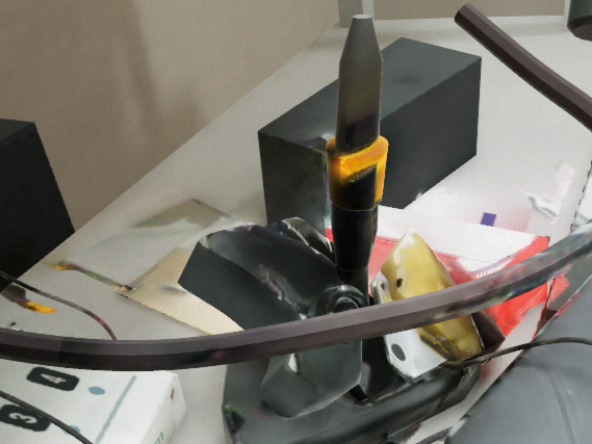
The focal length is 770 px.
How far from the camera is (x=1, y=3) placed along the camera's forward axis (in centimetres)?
93.7

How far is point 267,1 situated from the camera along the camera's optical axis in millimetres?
1504

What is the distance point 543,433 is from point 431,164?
304 millimetres

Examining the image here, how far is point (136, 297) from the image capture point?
0.57 meters

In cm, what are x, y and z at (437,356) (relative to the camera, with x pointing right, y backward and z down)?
(7.6, -43.0, 7.3)

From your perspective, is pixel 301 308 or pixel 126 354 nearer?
pixel 126 354

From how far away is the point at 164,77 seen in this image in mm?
1252

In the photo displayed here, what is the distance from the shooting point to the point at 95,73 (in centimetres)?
110.5

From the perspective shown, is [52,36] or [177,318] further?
[52,36]

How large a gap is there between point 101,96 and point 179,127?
206mm

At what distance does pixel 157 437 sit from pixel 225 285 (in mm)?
100

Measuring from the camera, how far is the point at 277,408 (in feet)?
1.31

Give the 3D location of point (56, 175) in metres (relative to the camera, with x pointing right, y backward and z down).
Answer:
(-0.338, -1.065, -0.066)

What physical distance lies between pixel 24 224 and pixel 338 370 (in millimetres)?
469

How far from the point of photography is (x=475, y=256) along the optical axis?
0.48 metres

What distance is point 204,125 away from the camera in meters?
1.37

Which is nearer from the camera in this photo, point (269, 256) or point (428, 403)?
point (269, 256)
